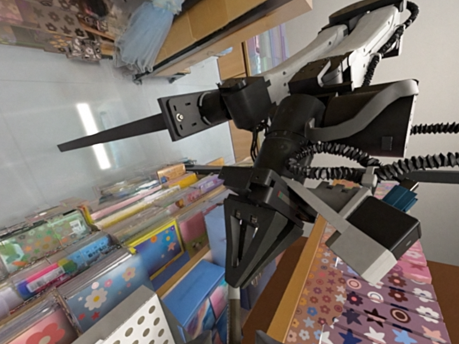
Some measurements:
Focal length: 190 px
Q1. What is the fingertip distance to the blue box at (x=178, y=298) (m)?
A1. roughly 0.24 m

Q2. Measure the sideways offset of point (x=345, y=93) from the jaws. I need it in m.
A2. right: 0.12 m

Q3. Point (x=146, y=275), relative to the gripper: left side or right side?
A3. left

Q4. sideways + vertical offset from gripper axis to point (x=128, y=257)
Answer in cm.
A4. left: 26 cm and down: 2 cm

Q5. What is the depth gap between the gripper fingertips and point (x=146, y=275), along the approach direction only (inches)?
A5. roughly 14 in

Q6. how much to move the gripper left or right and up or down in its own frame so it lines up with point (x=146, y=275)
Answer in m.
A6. left: 0.22 m and down: 0.07 m

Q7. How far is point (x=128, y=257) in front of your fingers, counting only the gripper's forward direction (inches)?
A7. roughly 13 in

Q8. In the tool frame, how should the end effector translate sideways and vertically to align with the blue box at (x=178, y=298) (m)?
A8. left: 0.10 m and down: 0.06 m

